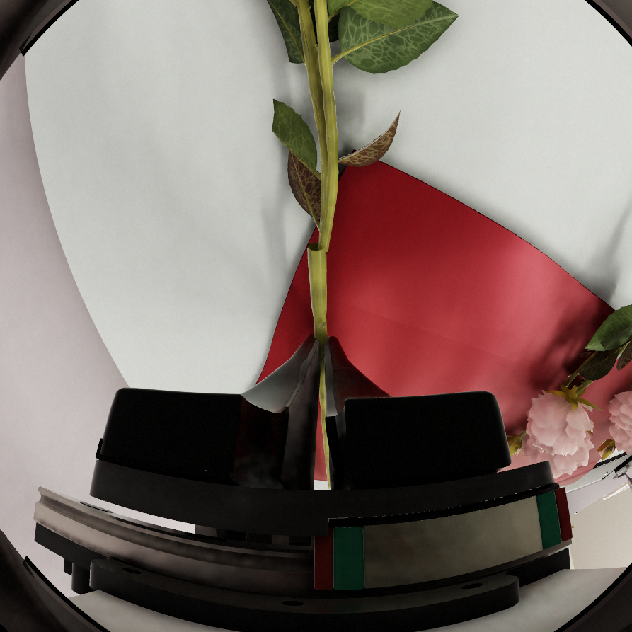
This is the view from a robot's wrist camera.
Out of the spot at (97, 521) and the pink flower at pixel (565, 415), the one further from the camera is the pink flower at pixel (565, 415).
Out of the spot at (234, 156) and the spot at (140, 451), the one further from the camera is the spot at (234, 156).
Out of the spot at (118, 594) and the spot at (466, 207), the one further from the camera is the spot at (466, 207).
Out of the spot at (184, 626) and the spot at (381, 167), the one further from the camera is the spot at (381, 167).
